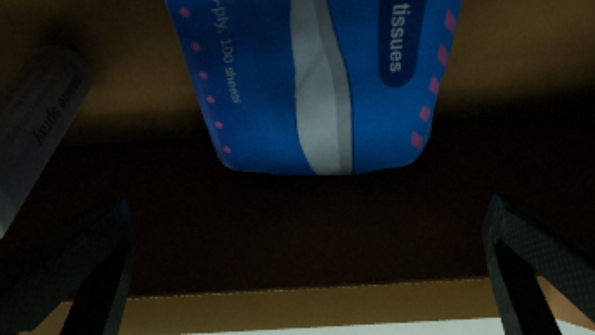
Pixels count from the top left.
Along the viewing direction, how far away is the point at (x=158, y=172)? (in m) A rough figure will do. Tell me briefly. About 0.21 metres from the camera.
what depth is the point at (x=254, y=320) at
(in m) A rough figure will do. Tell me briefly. Around 0.30 metres.
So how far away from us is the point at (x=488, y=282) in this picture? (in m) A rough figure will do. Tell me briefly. 0.30 metres or so.
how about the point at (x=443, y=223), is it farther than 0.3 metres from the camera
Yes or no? no
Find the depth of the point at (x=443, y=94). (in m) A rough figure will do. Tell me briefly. The depth is 0.21 metres.
